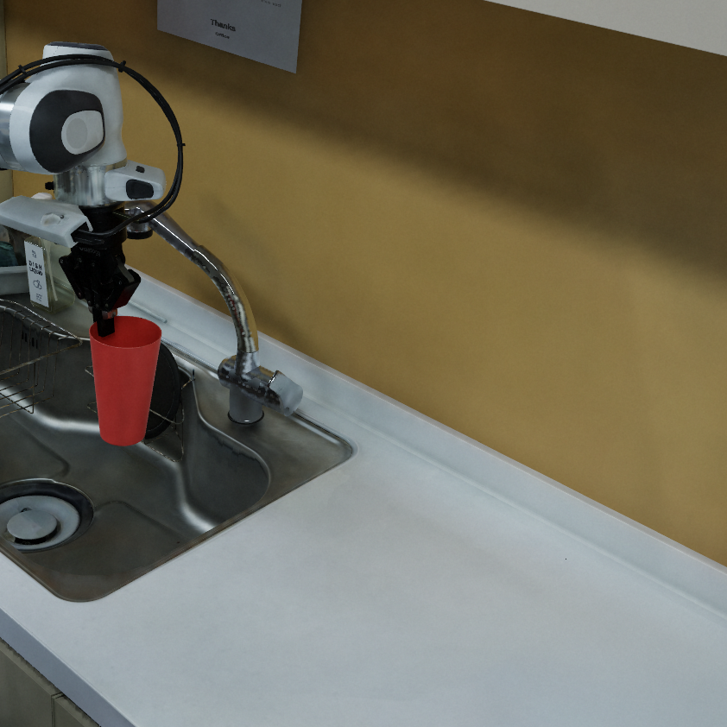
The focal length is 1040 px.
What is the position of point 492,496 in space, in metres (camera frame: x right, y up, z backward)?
(0.179, -0.183, -1.447)

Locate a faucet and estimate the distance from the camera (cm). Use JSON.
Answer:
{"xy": [252, 388], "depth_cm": 151.6}

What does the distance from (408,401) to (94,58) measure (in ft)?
2.123

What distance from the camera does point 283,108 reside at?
150.2 cm

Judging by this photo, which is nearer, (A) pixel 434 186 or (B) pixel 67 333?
(A) pixel 434 186

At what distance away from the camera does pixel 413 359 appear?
1.488m

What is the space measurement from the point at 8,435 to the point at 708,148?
1.245m

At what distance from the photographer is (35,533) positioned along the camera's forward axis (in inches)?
63.82

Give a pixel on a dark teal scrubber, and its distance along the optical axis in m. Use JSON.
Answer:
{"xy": [1, 257], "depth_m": 1.823}

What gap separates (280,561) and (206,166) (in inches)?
26.81

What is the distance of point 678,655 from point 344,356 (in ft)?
2.109

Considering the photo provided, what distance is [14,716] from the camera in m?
1.245

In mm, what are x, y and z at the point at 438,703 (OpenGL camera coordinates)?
(78, -356, -1099)

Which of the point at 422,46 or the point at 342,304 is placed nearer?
the point at 422,46

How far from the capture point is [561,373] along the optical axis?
1332 mm

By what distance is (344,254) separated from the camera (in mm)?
1512

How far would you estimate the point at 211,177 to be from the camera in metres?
1.646

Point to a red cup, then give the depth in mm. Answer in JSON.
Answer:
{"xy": [125, 373], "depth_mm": 1293}

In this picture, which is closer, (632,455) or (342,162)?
(632,455)

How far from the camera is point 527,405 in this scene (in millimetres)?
1382
